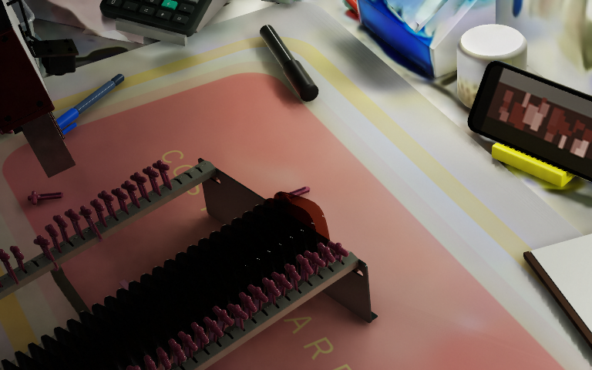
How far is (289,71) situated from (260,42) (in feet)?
0.308

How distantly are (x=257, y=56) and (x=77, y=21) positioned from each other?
0.730 ft

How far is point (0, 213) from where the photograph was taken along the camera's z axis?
43.51 inches

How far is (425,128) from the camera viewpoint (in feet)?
3.782

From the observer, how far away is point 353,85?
1221 mm

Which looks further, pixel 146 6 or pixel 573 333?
pixel 146 6

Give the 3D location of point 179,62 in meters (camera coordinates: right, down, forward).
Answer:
(-0.119, -0.125, 1.285)

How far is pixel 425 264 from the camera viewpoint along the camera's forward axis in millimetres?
1001

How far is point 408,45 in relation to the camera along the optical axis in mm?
1244

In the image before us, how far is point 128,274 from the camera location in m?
1.024

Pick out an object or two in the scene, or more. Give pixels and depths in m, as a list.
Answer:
- small maroon peg [44, 196]: 1.112 m
- metal rack [225, 205]: 1.043 m

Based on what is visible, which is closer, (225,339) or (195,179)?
(225,339)

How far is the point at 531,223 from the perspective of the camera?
1.030 meters

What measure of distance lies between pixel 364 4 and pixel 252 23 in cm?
12.4

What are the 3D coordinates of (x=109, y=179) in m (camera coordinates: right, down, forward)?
(-0.166, -0.004, 1.131)

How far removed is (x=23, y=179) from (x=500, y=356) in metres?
0.473

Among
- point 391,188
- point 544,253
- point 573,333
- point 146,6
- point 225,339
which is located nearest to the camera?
point 225,339

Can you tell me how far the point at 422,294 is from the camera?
0.974 m
